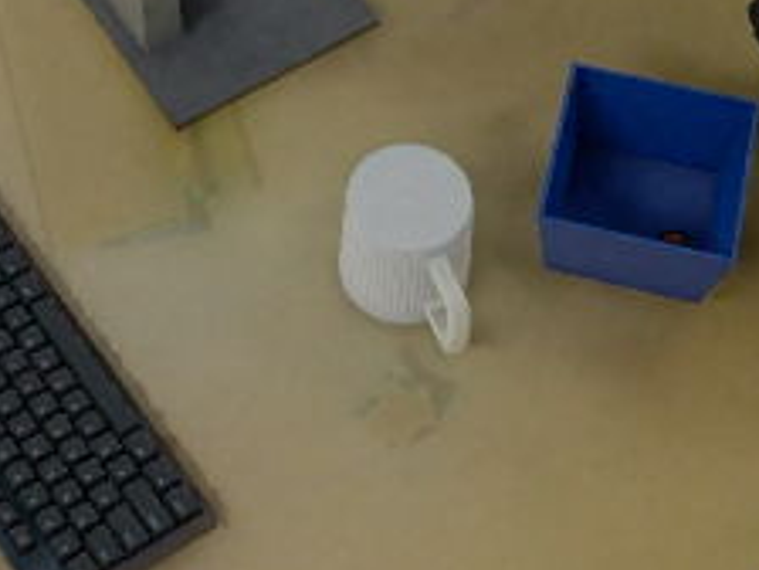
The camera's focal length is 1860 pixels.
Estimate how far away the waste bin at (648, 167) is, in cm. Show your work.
Actual span ≈ 14.4 cm
Edge pixels: (626, 287), (670, 82)
Span in the image = √((670 - 626)² + (287 - 82)²) = 210 px
Distance from the camera = focal length × actual span / span in the image = 1860 × 14.4 / 210 = 127.5 cm
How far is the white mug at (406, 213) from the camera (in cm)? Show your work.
Actual span ≈ 12.1 cm
Edge pixels: (403, 321), (409, 146)
Span in the image = √((409 - 403)² + (321 - 146)²) = 175 px
Distance from the camera = focal length × actual span / span in the image = 1860 × 12.1 / 175 = 128.6 cm
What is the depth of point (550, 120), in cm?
136.0
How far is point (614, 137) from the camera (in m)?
1.325
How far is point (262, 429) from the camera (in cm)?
122.5
